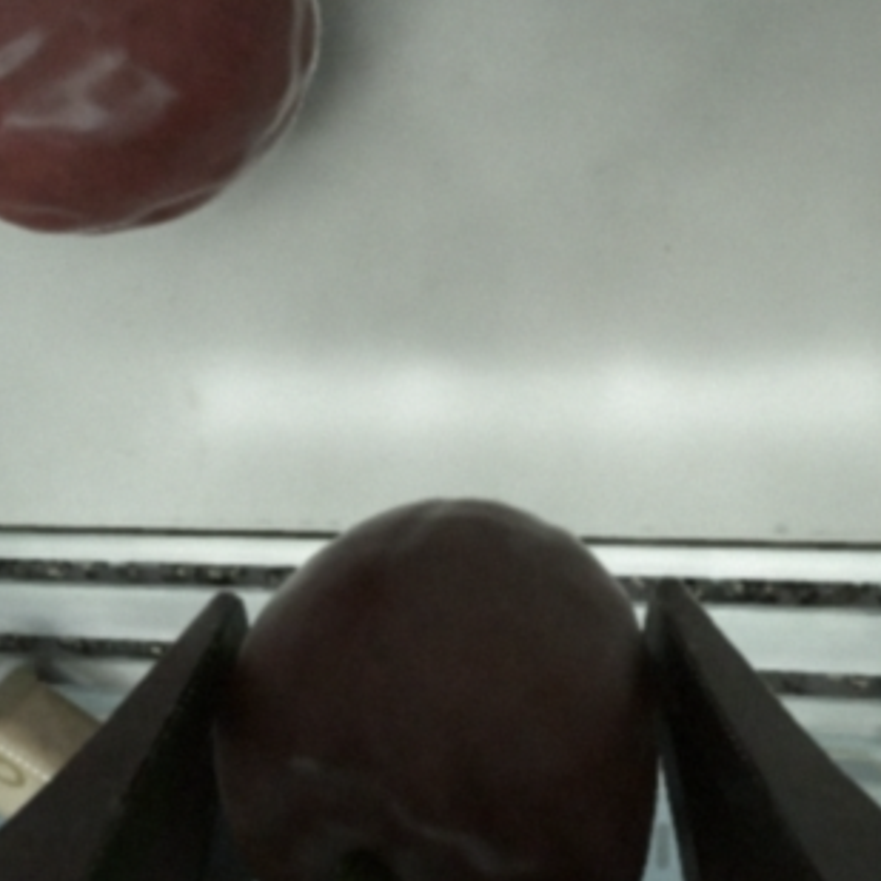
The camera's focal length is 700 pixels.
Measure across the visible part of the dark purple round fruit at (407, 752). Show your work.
True size ≈ 4.9 cm
Edge pixels: (214, 752), (658, 752)
Size in pixels = 658 − 214 = 444 px
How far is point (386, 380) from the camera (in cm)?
19.0
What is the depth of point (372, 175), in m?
0.174
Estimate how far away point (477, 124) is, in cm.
16.7
